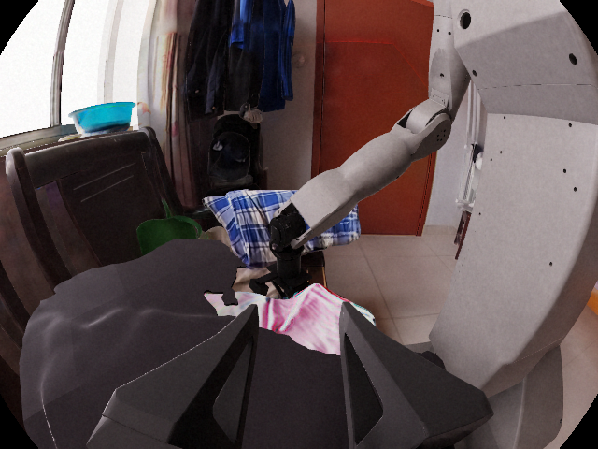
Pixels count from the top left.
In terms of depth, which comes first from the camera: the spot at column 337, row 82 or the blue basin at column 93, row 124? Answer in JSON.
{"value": "blue basin at column 93, row 124"}
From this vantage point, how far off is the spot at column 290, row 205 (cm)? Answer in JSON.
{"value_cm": 51.9}
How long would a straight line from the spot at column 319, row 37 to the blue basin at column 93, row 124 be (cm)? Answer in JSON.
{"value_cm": 150.1}
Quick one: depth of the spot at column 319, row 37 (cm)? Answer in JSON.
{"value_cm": 131.5}
